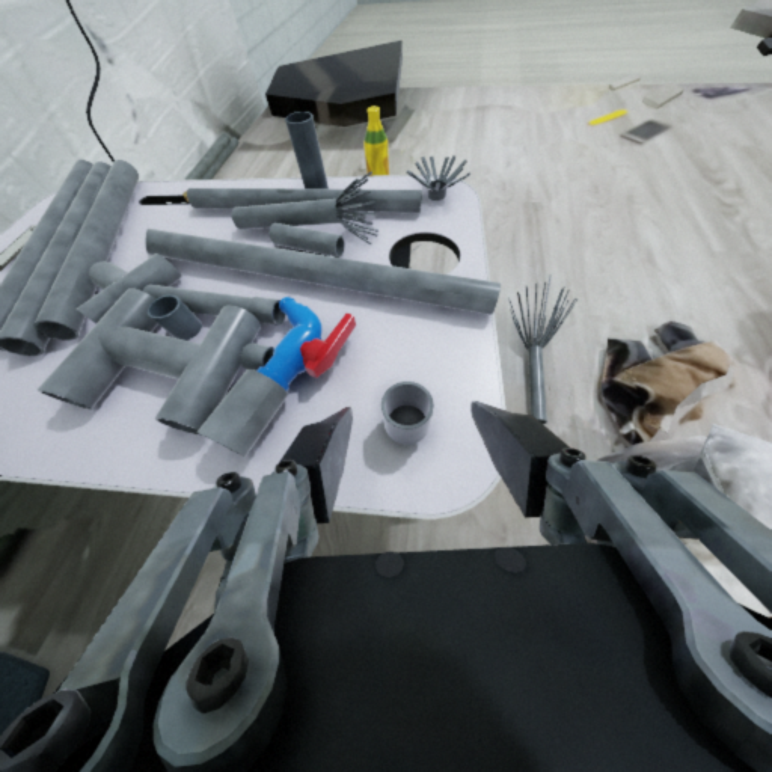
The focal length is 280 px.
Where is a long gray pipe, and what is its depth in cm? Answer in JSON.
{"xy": [456, 294], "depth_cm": 23.4}
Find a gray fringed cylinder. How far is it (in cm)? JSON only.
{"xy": [300, 217], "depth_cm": 29.7}
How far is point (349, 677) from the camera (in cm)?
3.3
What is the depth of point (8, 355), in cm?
26.1
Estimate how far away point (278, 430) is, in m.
0.209
